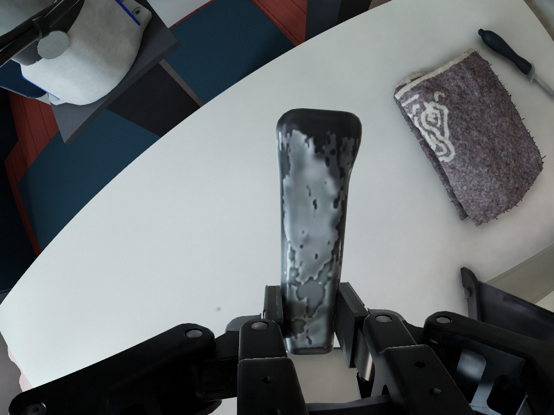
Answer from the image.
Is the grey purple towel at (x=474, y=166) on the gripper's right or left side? right
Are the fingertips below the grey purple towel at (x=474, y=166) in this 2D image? yes
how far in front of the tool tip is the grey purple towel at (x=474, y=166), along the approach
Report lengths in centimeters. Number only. 12.7
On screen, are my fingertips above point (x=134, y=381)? yes
